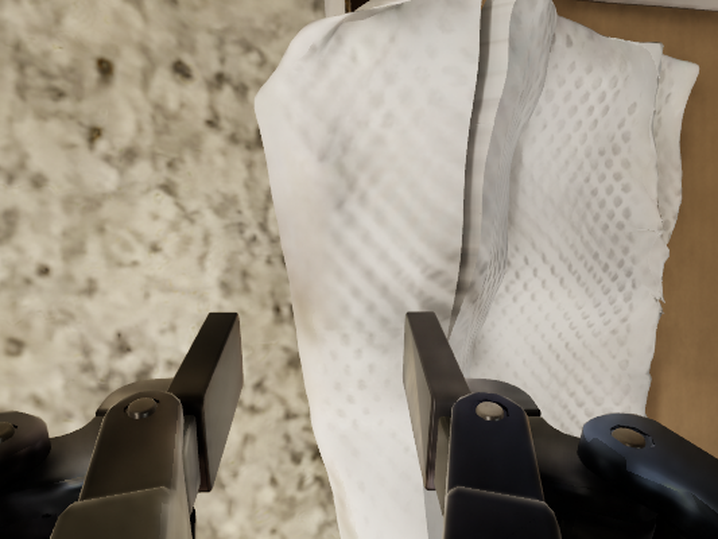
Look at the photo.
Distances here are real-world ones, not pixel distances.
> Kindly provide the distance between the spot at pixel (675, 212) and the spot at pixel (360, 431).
165 mm
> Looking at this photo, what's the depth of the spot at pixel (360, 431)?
142 mm
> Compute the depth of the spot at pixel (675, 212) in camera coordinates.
209 mm
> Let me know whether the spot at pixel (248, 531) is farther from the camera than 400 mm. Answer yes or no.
no
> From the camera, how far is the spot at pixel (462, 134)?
123 mm
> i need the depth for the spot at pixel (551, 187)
180 mm
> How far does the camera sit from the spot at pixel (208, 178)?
173 mm
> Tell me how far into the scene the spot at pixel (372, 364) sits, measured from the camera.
133 mm
